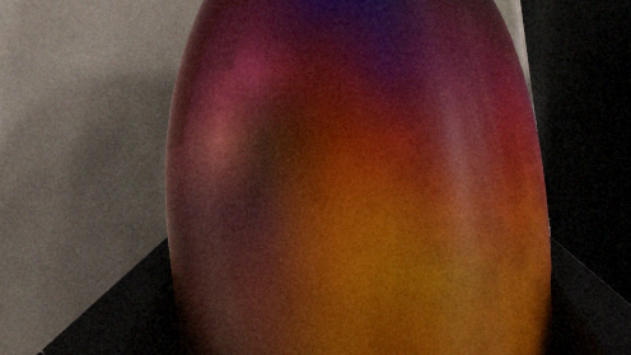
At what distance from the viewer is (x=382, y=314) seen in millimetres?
94

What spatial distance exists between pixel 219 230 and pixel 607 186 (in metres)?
0.161

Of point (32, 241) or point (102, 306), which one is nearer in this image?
point (102, 306)

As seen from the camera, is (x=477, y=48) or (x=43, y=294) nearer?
(x=477, y=48)

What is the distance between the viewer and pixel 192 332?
4.03 inches

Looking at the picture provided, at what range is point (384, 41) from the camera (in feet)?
0.327

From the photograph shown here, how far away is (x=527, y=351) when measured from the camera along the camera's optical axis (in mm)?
98

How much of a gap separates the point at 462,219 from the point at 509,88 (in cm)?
2.4

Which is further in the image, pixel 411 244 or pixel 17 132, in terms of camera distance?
pixel 17 132

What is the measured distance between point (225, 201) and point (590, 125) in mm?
160

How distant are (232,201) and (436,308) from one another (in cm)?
3.1

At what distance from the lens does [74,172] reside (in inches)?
7.18

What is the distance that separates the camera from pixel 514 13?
207mm

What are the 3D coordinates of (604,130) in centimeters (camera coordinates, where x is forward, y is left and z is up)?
(22.3, -9.3, 1.5)

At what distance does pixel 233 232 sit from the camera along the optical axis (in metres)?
0.098

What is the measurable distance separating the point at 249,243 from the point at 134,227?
94mm

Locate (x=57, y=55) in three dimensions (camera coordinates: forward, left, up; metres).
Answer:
(0.186, 0.067, 0.032)

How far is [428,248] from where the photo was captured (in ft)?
0.310

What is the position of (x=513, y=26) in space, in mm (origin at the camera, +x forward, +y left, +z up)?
(207, -59, 45)

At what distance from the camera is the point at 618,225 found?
218 millimetres
